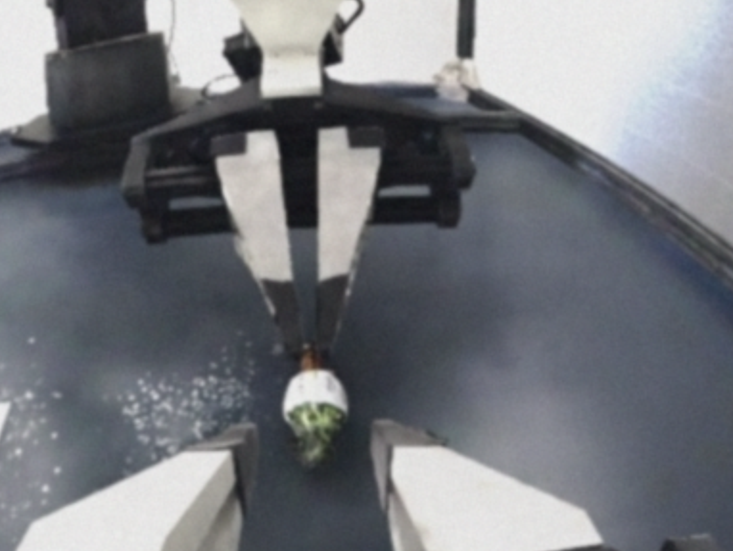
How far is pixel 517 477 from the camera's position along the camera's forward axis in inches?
7.33

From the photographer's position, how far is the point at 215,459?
0.113 metres

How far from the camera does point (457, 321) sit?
0.270 meters

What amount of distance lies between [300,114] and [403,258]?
120 mm

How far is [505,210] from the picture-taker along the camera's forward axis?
392 millimetres

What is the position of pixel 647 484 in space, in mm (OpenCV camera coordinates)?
(107, 75, 181)

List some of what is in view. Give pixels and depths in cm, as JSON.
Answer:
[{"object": "candy", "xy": [331, 402], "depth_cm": 18.1}]

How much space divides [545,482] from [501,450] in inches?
0.85

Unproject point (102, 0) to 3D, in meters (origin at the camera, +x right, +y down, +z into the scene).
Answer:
(-0.241, -0.268, 0.446)

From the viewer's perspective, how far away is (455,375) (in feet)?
0.770

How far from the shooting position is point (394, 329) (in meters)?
0.263

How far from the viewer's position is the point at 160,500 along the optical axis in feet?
0.287

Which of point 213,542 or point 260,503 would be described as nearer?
point 213,542

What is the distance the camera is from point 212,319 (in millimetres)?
268

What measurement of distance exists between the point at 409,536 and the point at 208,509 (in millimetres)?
47

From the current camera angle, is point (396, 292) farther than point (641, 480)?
Yes

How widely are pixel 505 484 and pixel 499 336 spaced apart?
0.554 feet

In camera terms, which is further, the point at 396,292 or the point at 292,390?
the point at 396,292
